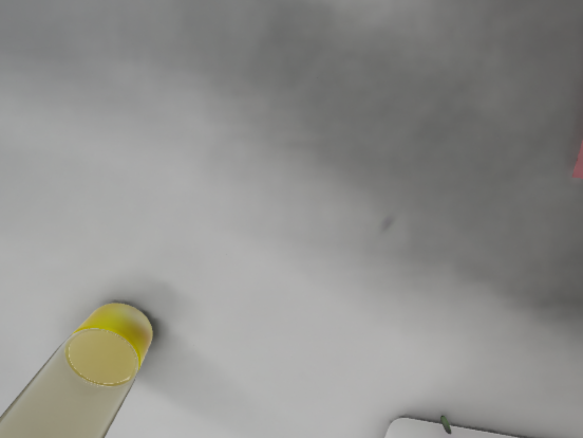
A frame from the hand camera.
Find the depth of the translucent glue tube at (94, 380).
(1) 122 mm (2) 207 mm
1
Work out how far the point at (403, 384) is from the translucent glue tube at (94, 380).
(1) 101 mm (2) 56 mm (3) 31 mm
1
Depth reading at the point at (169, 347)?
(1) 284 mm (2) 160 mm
2
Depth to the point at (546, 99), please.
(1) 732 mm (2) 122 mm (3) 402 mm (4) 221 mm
2
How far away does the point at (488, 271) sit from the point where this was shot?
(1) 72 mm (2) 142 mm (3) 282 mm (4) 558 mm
2
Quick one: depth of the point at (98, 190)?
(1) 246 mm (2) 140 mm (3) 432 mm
2
